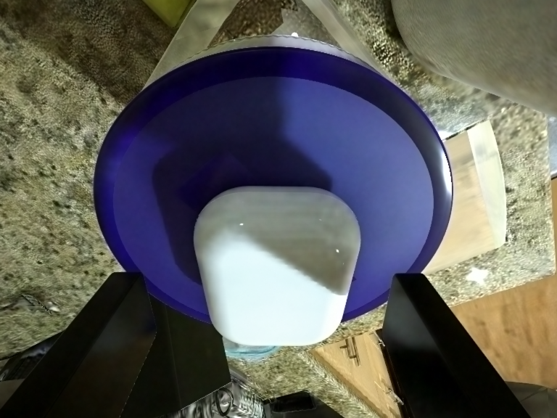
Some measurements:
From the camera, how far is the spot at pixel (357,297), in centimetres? 11.2cm
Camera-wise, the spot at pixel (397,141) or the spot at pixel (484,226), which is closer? the spot at pixel (397,141)
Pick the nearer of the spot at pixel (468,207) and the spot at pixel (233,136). the spot at pixel (233,136)
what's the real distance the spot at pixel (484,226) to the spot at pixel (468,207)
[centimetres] 5.4cm
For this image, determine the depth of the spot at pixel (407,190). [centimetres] 8.2cm
